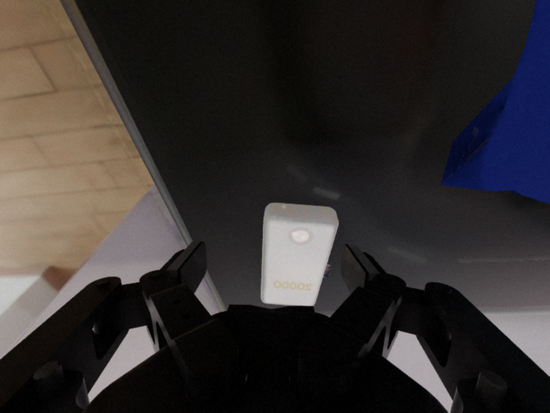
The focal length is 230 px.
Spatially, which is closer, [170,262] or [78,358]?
[78,358]

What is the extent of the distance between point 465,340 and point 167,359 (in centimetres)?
8.7

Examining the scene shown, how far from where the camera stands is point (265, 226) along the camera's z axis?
223 millimetres

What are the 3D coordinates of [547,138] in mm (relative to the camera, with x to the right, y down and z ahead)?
(179, -45, 151)

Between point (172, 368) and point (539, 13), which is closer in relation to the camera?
point (172, 368)

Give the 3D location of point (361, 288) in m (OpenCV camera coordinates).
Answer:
(0.031, 0.030, 0.084)

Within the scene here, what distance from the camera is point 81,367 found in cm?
7.2

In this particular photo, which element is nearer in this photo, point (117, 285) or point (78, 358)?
point (78, 358)

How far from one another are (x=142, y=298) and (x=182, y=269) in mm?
20

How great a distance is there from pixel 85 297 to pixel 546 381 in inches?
5.47

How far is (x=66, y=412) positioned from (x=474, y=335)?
111mm

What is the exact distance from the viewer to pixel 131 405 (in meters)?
0.050

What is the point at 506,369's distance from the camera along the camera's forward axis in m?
0.059

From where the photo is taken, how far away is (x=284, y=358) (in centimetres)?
6.2

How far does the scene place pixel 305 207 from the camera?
0.740 feet

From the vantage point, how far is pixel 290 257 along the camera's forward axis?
245 millimetres

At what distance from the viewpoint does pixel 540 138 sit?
151 millimetres

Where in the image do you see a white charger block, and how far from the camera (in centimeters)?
(304, 252), 23.9 centimeters
